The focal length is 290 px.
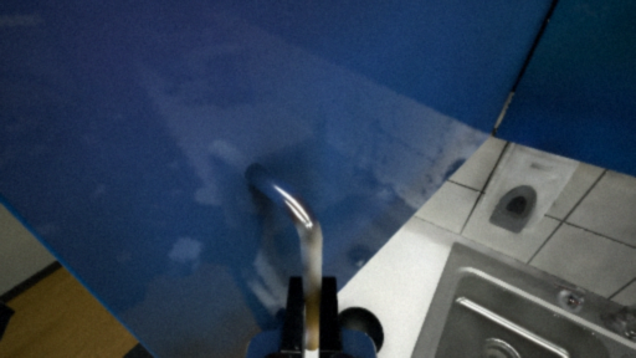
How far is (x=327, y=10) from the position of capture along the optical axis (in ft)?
0.28

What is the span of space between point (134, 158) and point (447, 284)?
0.94 meters

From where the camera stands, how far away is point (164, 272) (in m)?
0.09

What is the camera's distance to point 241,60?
0.241 feet

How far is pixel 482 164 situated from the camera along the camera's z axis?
0.81 metres

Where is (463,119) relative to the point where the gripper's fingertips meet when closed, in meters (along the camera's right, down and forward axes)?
(0.134, -0.105, 0.130)

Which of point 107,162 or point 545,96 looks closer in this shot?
point 107,162

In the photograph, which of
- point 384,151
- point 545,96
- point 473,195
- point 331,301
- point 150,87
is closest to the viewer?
point 150,87

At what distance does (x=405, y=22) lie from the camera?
0.392 feet

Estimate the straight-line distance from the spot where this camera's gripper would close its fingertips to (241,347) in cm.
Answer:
5.4

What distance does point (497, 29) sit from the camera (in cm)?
20.9

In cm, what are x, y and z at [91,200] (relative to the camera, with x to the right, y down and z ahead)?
(-4.9, 0.5, 6.3)

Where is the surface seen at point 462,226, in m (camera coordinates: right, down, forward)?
(0.481, 0.159, 0.957)

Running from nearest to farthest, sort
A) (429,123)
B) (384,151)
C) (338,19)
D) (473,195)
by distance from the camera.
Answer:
(338,19), (384,151), (429,123), (473,195)

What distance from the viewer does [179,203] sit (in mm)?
80

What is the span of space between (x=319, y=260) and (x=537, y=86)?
38.4 centimetres

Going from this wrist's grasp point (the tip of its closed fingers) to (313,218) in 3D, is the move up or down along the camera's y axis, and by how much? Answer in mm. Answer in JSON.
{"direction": "up", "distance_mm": 40}

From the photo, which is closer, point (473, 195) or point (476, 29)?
point (476, 29)

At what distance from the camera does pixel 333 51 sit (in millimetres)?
96

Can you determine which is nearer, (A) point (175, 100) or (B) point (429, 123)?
(A) point (175, 100)

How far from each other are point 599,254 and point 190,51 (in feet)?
3.50

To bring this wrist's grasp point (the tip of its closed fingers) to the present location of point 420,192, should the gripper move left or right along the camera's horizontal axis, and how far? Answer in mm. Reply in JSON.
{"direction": "right", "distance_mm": 97}

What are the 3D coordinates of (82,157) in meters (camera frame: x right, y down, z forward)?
(-0.047, -0.004, 0.058)

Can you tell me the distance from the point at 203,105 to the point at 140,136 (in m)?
0.02

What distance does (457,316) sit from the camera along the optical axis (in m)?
0.90

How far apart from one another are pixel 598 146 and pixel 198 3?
45.2 centimetres

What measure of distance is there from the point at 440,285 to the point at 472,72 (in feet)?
2.54
